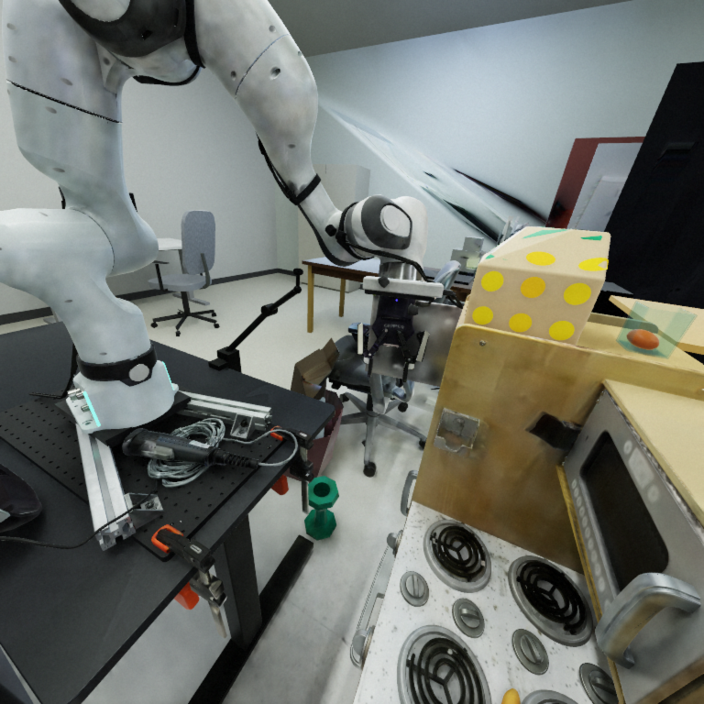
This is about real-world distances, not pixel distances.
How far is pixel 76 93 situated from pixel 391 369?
2.520ft

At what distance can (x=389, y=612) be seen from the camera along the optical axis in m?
0.493

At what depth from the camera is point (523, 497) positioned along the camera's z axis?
563mm

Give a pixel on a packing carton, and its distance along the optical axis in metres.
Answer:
[308, 381], 1.185 metres

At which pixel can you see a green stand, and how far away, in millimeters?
(323, 529), 1155 millimeters

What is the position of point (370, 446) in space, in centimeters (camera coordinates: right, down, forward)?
(9.8, 49.4, 147.8)

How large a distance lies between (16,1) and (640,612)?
845 mm

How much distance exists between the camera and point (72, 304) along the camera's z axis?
1.456 ft

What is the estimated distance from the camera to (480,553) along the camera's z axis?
0.580 meters

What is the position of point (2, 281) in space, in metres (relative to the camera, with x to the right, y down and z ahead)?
(-0.473, -0.095, 0.383)

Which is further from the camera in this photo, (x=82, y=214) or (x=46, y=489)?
(x=46, y=489)

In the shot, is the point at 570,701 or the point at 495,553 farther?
the point at 495,553

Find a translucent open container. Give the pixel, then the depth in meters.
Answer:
(643, 330), 0.465 meters

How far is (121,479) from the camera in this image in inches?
20.32

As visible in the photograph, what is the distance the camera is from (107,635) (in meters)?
0.342

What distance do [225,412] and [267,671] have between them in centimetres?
78.4

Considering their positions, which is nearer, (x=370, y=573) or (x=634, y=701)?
(x=634, y=701)

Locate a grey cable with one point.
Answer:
(197, 425)

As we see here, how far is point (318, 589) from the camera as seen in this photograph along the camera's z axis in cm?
98.9

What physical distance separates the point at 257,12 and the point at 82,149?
11.15 inches

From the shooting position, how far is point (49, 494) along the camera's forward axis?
1.621 feet
